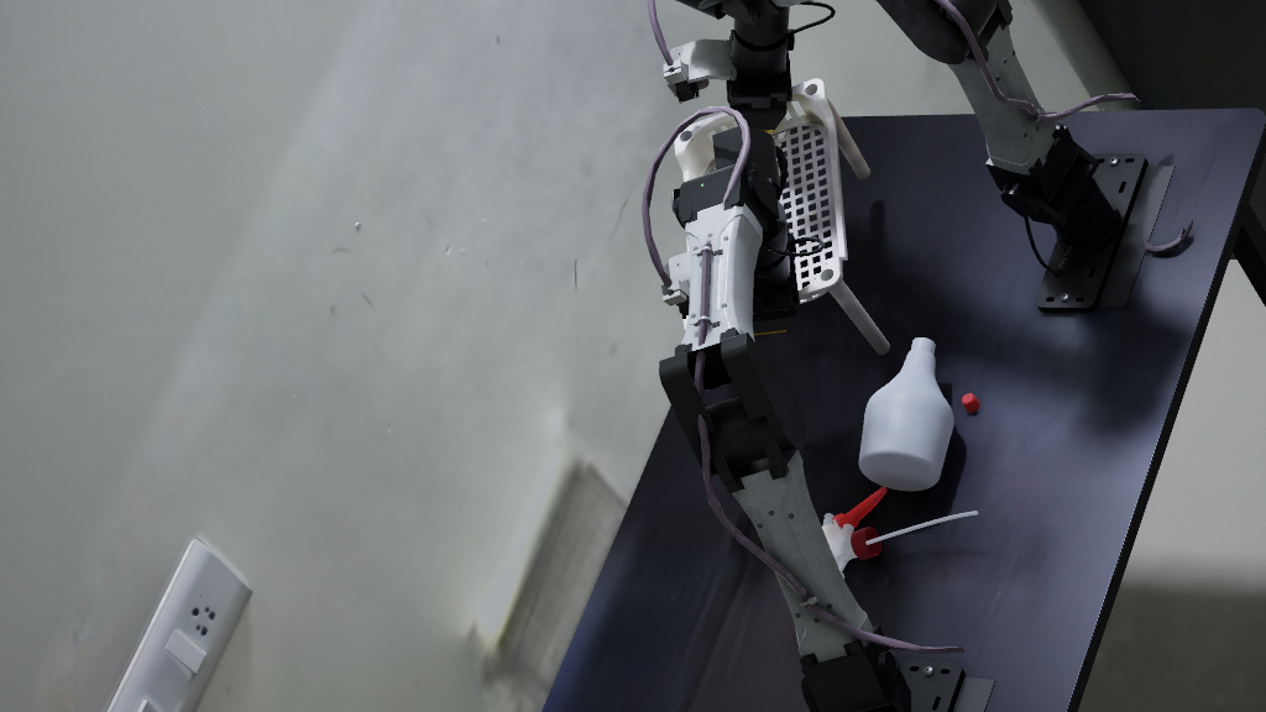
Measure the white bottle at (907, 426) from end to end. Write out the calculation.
Actual span ≈ 16.2 cm
Edge pixels: (900, 490), (919, 337)
Span in pixels = √((919 - 900)² + (490 - 337)²) = 154 px
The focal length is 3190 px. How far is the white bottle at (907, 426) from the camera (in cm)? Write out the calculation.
Distance = focal length · actual span / span in pixels = 3190 · 16.2 / 154 = 335.6 cm
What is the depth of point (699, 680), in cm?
325.3
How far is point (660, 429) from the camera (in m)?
3.491
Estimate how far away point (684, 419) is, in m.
2.926
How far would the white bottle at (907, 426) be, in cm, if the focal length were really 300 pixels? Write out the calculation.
Distance = focal length · actual span / span in pixels = 300 · 16.2 / 154 = 31.6 cm
